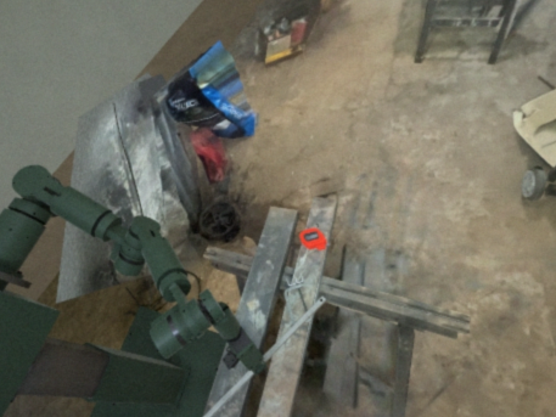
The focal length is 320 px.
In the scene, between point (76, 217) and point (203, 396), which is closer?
point (76, 217)

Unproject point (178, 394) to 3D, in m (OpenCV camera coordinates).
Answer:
(-0.458, 0.836, 1.423)

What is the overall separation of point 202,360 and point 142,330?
383 mm

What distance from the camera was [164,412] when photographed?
1408 millimetres

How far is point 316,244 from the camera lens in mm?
1012

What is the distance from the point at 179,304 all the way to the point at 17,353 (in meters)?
0.516

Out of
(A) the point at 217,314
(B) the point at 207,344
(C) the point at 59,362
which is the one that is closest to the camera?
(A) the point at 217,314

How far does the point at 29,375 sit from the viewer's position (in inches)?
29.91

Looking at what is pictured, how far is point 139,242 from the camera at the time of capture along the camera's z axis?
27.72 inches

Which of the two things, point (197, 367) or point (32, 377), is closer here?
point (32, 377)

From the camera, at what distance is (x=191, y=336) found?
518 mm

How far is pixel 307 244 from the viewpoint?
101.4 centimetres

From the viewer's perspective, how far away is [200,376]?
1.455 metres

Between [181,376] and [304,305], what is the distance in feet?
2.823

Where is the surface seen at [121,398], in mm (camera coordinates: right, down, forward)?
(-554, 664, 1080)

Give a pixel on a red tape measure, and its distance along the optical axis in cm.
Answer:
(318,238), 101.6 cm

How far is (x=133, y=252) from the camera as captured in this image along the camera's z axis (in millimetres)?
705

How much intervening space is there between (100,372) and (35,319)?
35.8cm
